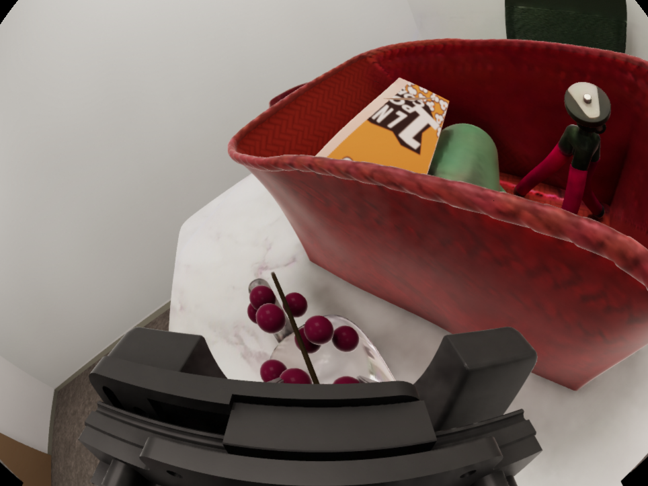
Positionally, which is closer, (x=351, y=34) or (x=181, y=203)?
(x=351, y=34)

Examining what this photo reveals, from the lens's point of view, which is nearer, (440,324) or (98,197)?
(440,324)

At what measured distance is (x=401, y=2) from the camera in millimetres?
1025

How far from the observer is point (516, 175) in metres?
0.272

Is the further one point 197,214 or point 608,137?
point 197,214

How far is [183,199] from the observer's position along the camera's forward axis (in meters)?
1.305

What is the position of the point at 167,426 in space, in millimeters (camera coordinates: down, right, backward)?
(30, -26, -33)

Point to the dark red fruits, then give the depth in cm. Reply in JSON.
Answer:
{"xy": [304, 338], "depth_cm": 16.7}

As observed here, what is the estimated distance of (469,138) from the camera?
0.737ft

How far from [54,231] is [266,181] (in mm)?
1760

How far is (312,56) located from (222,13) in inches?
19.13

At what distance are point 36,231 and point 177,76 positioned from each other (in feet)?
4.150

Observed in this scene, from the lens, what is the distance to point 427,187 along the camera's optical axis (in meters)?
0.085

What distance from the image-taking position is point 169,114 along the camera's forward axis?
3.404 ft

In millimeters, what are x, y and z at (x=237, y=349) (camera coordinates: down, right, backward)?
(123, -100, -288)

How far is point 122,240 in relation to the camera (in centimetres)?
127.8

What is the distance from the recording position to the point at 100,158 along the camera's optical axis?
3.260ft

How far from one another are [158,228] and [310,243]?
1398mm
